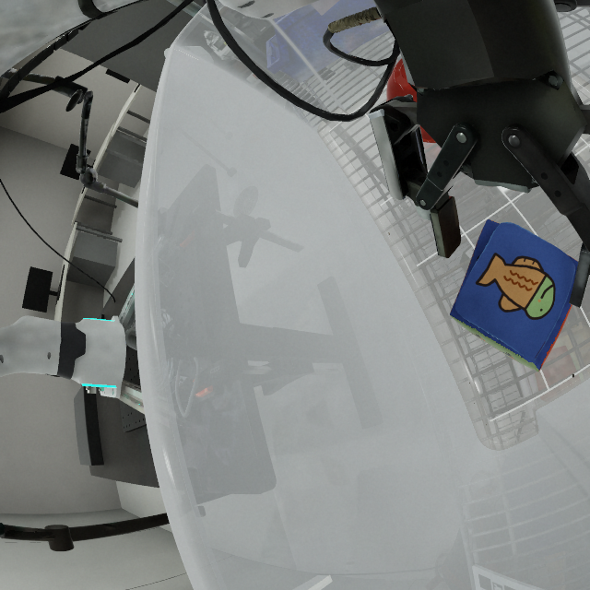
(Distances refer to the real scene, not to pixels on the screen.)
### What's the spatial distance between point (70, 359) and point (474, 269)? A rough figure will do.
0.61 metres

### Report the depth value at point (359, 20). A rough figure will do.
0.10 metres

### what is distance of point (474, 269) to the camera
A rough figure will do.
0.17 metres

